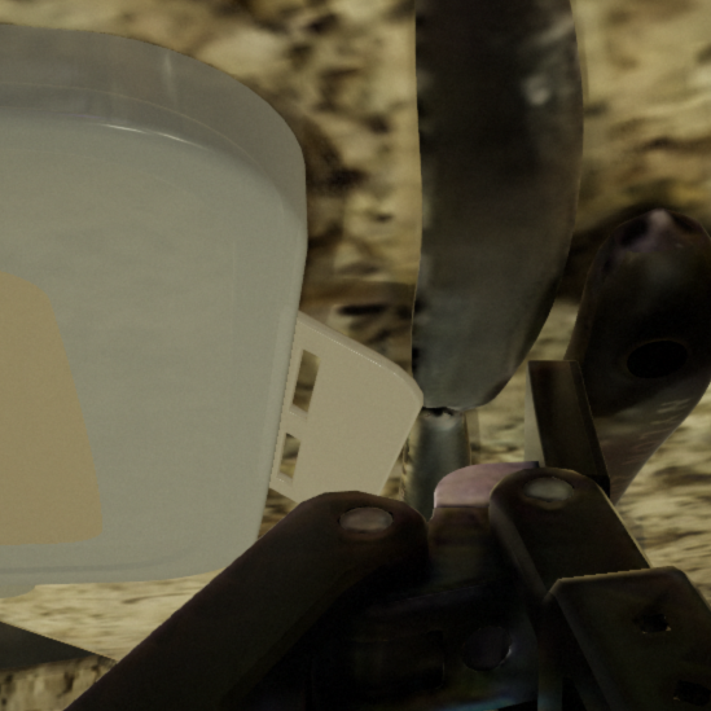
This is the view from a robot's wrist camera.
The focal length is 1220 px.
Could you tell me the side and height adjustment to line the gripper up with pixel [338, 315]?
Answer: Go 0.051 m left and 0.010 m up.
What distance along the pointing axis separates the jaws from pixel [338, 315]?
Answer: Estimated 0.017 m.
